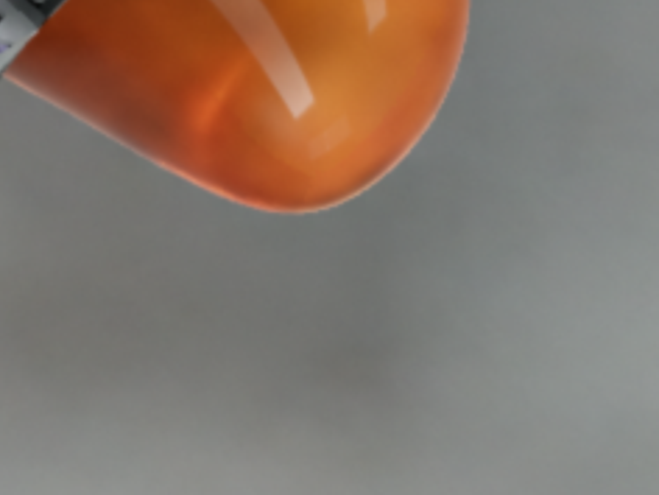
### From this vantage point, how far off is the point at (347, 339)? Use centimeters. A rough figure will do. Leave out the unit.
66

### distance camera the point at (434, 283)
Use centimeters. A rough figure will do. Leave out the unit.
67

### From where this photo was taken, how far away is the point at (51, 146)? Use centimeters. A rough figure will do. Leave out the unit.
69

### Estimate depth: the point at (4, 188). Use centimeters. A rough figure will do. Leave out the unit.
68

